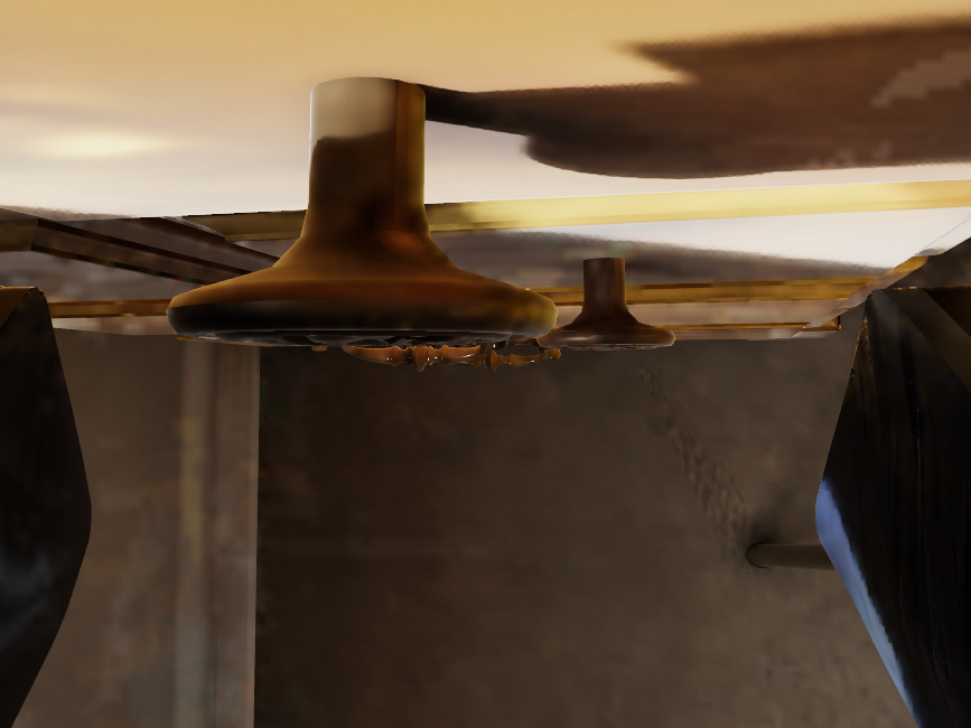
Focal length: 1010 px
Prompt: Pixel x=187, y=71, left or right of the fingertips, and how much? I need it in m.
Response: Left by 0.02 meters

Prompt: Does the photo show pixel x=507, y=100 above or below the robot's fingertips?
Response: Above

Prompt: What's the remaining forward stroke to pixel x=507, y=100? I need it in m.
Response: 0.02 meters

